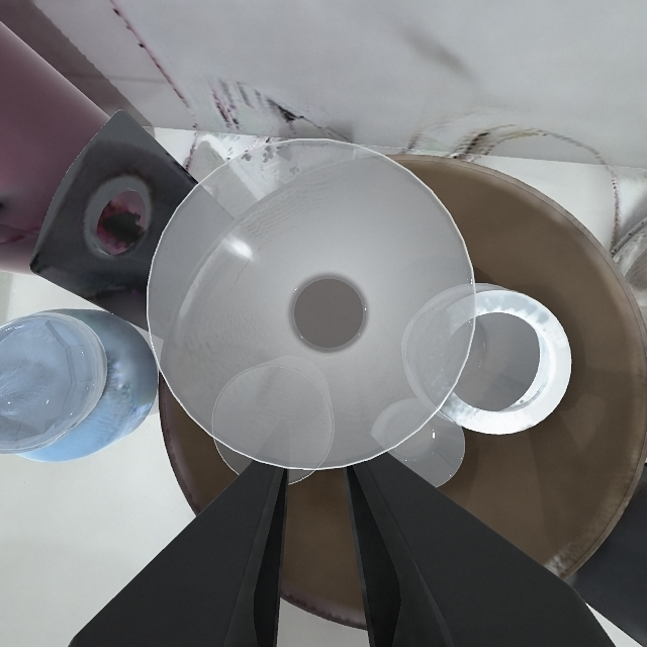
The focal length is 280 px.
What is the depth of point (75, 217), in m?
0.101
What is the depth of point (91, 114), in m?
0.128
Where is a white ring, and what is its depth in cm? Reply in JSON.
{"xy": [545, 402], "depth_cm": 11.5}
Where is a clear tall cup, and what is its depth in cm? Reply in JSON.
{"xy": [342, 317], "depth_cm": 17.8}
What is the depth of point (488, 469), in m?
0.156
